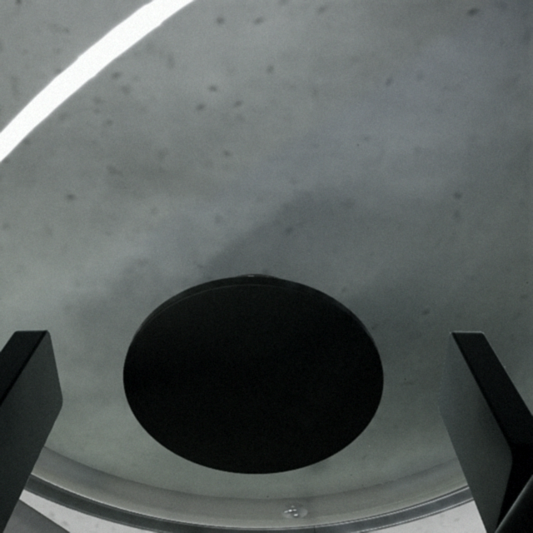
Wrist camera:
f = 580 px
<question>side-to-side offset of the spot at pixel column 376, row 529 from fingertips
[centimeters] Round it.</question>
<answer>5 right</answer>
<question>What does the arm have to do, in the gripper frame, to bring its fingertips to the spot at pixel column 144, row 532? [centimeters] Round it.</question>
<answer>5 left, 15 down, 7 forward</answer>
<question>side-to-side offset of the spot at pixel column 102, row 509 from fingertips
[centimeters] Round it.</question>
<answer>6 left</answer>
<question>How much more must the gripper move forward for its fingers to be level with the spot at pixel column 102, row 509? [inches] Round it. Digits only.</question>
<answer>2</answer>
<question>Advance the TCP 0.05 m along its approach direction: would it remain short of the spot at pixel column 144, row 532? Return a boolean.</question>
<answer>true</answer>
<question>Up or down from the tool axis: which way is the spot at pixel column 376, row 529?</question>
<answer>down</answer>
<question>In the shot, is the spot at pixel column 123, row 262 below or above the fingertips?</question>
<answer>above</answer>
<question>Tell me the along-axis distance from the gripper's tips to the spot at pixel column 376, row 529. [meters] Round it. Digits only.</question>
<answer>0.05</answer>
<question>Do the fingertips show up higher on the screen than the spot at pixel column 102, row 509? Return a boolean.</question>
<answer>true</answer>
